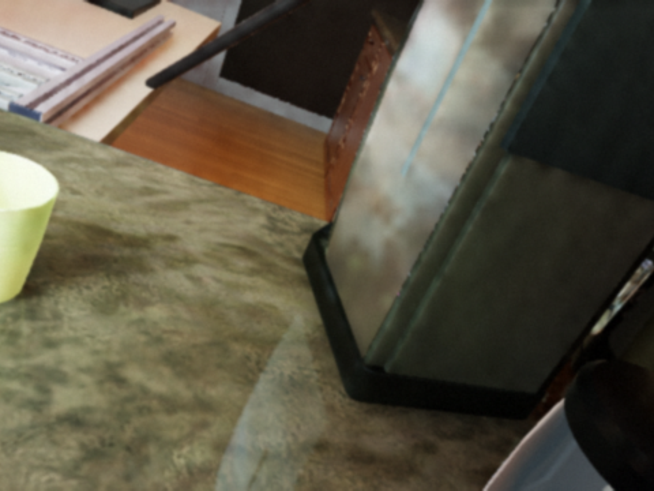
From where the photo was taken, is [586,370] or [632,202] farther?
[632,202]

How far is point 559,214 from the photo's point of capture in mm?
396

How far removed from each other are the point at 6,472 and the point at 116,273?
0.195 meters

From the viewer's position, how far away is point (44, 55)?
83.7cm

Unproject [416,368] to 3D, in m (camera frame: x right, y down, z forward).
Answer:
(0.069, 0.095, 0.451)

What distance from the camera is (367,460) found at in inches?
16.16

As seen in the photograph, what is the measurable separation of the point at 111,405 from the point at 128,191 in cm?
28.0

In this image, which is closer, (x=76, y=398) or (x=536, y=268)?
(x=76, y=398)

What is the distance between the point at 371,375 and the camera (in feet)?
1.452

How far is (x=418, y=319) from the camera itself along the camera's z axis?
0.423 metres

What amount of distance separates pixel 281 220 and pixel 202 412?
31.1 centimetres

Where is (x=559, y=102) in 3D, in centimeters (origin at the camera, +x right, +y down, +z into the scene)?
(13.8, -8.4, 34.6)

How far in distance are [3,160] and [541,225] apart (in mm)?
373

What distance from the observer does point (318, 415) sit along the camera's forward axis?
429 mm

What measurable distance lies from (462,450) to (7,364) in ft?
1.078

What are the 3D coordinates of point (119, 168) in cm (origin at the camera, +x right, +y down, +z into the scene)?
(-22.1, -8.2, 62.5)

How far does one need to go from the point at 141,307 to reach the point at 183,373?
7.2cm

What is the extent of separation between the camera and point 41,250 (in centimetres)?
46.7

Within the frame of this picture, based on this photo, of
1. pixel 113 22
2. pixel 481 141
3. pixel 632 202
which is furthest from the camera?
pixel 113 22

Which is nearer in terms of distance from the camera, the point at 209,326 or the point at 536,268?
the point at 536,268

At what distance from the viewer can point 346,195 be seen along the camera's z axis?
0.541 m

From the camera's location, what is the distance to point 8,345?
377 millimetres

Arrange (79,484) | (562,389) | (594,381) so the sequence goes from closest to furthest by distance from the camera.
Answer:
1. (594,381)
2. (79,484)
3. (562,389)
